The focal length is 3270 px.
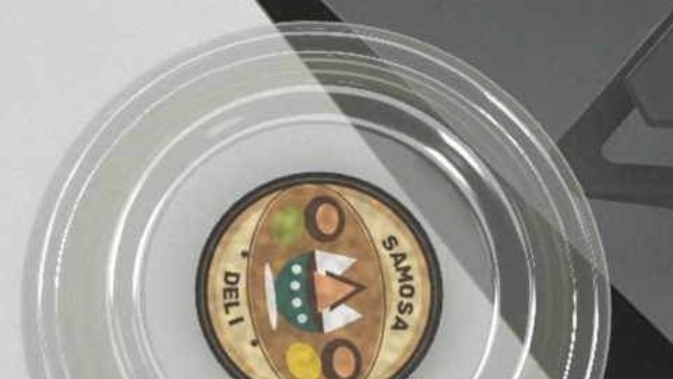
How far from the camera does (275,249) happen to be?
847mm

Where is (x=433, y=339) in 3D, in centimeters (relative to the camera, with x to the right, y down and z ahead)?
(2.5, 3.9, 84.2)

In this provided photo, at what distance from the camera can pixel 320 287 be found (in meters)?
0.844

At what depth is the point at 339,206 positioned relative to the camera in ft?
2.790

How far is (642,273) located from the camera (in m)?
1.385

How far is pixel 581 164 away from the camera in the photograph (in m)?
0.889

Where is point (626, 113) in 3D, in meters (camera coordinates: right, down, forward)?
(0.080, -0.021, 0.904)

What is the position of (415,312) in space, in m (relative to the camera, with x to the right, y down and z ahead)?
(0.020, 0.032, 0.844)

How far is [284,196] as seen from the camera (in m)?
0.850

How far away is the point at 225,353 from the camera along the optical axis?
839 millimetres

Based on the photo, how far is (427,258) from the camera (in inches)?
33.38

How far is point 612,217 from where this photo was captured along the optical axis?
1391 millimetres
